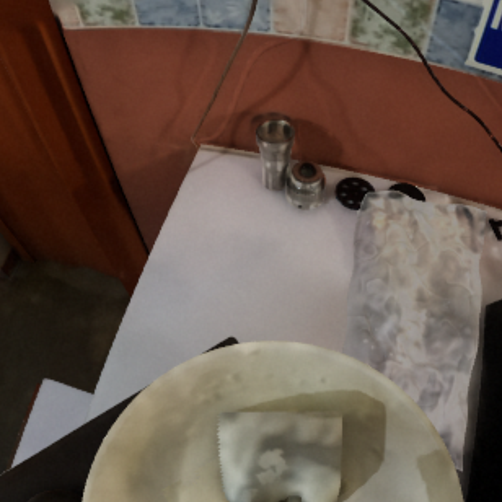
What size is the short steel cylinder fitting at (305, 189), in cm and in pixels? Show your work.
Actual size ≈ 7.2 cm
Opposite edges: (305, 161), (305, 210)
Size in pixels = 210 - 161 = 49 px
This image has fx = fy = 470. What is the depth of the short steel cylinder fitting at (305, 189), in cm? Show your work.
Depth = focal length × actual size / size in pixels = 470 × 7.2 / 49 = 69.1 cm
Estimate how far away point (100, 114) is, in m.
0.747
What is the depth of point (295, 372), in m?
0.267
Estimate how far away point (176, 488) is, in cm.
25.3
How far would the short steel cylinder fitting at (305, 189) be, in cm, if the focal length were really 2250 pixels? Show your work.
Depth = focal length × actual size / size in pixels = 2250 × 7.2 / 49 = 330.6 cm
